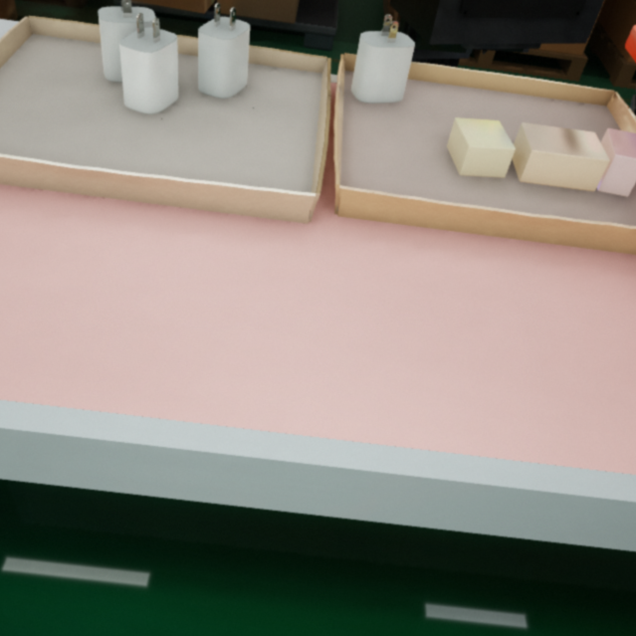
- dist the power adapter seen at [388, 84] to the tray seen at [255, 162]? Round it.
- 15 cm
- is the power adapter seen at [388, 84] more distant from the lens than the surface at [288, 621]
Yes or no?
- no
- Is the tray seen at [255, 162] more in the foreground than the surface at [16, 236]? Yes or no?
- no
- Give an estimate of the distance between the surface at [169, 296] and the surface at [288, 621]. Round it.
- 49 cm
